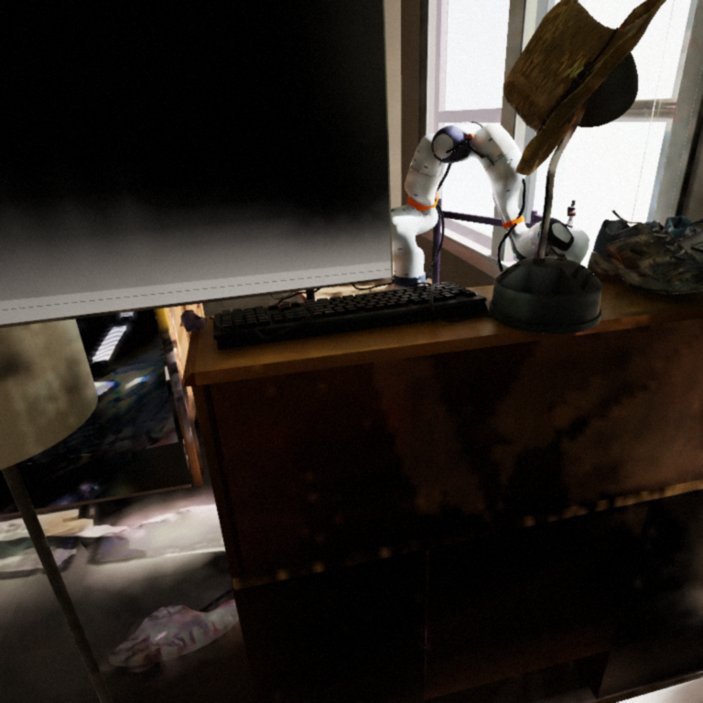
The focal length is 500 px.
| the desk lamp @ x=530, y=302 distance to camera | 743 mm. |
| proximity winner the point at x=612, y=285 vs the point at x=359, y=263 | The point at x=359, y=263. |
| lens-to-straw hat @ x=567, y=67 distance | 729 mm. |
| depth of the point at x=315, y=145 | 555 mm. |
